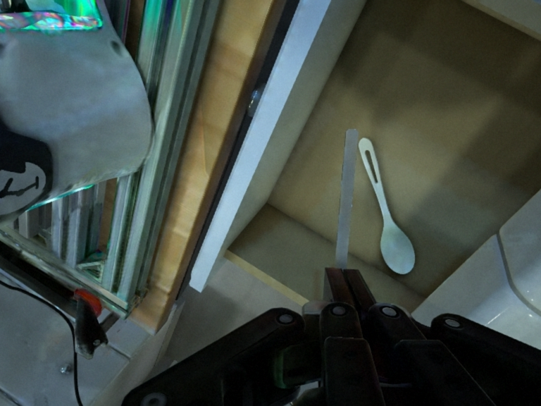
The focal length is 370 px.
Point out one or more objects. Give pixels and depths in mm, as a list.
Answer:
- spoon [392, 247]: 391 mm
- thin stir stick [347, 189]: 154 mm

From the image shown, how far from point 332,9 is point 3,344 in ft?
5.148

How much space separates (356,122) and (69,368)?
138.4cm

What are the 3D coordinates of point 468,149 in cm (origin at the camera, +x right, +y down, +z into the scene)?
(17.6, -4.7, 32.2)

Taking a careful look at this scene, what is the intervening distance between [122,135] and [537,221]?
0.269m

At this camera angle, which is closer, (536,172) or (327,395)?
(327,395)

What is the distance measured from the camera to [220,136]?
325 millimetres

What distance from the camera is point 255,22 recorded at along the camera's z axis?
0.885 feet

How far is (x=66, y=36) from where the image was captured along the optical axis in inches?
9.42

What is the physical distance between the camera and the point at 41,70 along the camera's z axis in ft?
0.731

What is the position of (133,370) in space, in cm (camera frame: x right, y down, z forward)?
(-58.3, 71.2, 156.5)

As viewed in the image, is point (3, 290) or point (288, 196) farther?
point (3, 290)

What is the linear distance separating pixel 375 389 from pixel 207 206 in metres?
0.333

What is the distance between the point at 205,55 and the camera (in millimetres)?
296

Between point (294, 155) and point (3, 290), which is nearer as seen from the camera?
point (294, 155)

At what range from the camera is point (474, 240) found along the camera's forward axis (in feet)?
1.171

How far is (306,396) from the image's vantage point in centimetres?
8.9

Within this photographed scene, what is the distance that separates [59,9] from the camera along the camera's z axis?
26.7 centimetres
